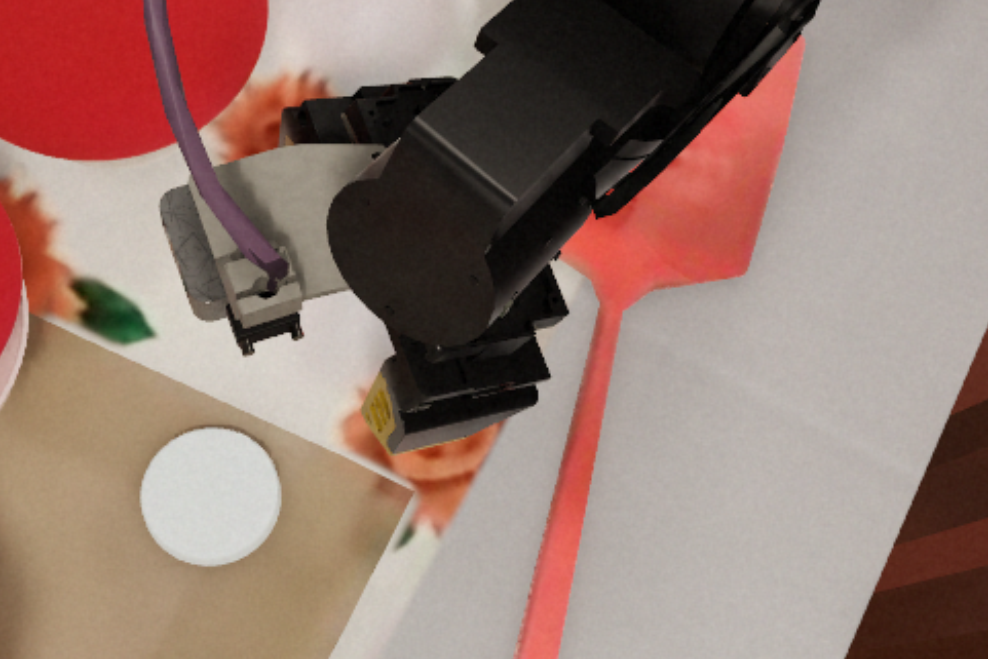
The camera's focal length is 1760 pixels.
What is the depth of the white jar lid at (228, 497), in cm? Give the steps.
Physical size ≈ 5.7 cm
Edge pixels: (140, 497), (280, 497)
Size in the image = 280 - 140 = 140 px
Depth = focal length × physical size / size in the image = 1760 × 5.7 / 140 = 71.7 cm
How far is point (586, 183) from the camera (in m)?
0.520
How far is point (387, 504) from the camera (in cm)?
75.0
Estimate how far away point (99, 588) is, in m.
0.719
